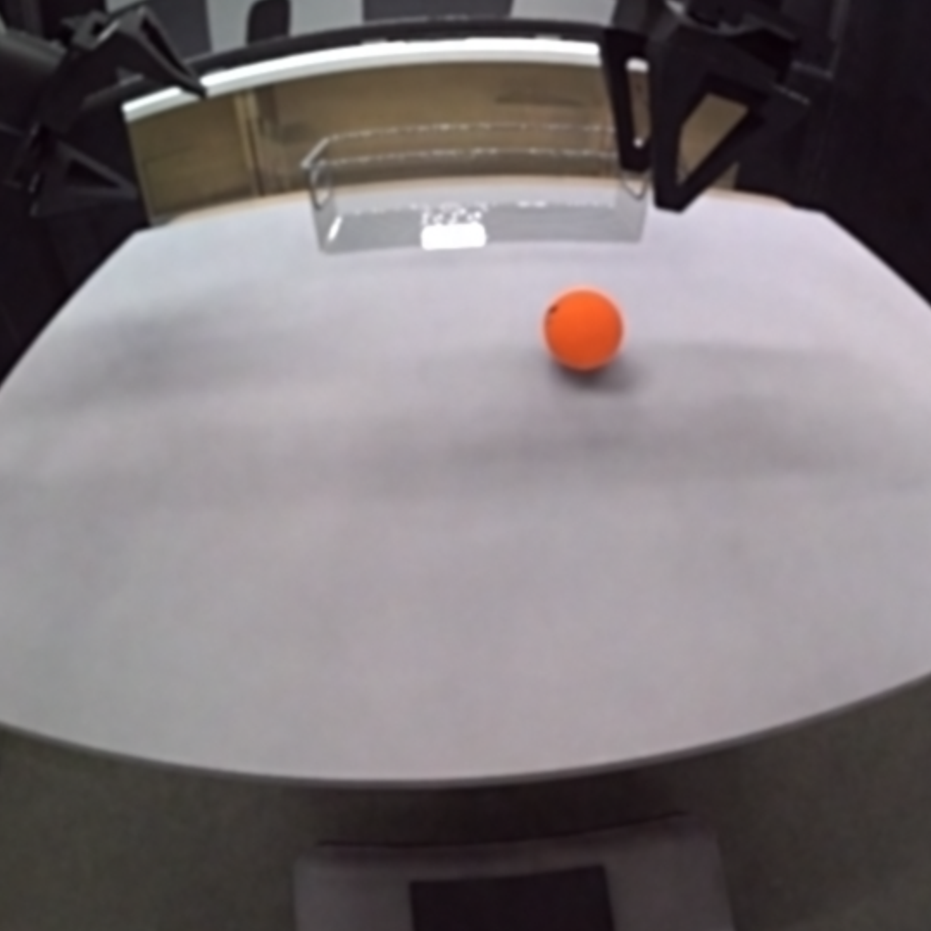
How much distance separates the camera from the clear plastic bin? 32.3 cm
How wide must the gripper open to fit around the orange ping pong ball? 3.9 cm
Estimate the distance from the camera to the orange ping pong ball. 23.7 cm
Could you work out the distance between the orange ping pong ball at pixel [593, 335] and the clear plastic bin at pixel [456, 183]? 17.9 cm
